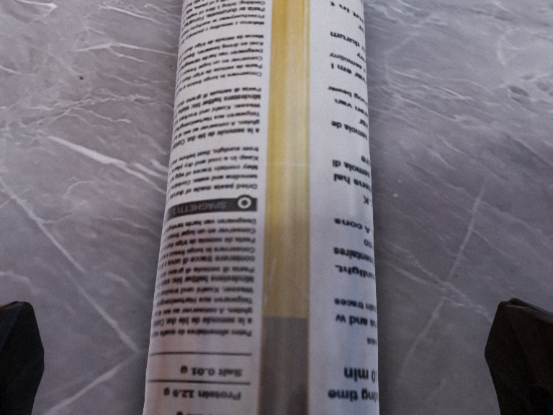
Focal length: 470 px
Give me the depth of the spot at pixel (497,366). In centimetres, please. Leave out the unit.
8.4

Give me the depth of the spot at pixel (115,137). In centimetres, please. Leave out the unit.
17.4

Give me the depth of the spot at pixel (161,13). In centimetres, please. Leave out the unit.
19.8

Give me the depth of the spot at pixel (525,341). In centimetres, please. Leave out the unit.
7.4

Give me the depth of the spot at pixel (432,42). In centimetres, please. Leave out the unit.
19.1

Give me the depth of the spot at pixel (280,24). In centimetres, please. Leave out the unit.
14.8

